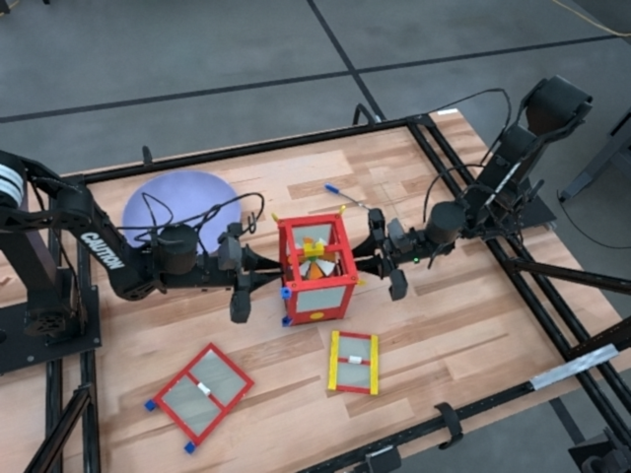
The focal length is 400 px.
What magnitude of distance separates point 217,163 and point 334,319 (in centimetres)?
50.8

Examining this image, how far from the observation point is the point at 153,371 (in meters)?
0.73

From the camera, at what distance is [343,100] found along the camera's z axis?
2.40 m

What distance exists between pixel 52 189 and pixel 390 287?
550 millimetres

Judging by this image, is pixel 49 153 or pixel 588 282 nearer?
pixel 588 282

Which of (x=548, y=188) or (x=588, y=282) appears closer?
(x=588, y=282)

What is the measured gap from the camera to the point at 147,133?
210.7 cm

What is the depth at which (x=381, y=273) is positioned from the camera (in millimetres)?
733

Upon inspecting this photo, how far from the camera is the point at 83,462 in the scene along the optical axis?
62.2 centimetres

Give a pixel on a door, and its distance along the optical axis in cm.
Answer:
(195, 401), 69.9 cm

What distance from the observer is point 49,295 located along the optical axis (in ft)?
1.96

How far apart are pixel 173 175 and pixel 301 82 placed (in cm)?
173.0

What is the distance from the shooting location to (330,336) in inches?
31.06

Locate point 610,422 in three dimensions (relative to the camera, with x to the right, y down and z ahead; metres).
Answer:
(0.540, 0.340, 0.733)

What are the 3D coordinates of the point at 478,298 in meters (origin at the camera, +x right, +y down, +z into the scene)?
(0.352, 0.133, 0.864)

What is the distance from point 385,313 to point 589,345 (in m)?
0.37

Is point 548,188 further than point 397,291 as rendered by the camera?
Yes

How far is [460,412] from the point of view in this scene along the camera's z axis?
71.3 cm

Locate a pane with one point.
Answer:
[345,371]
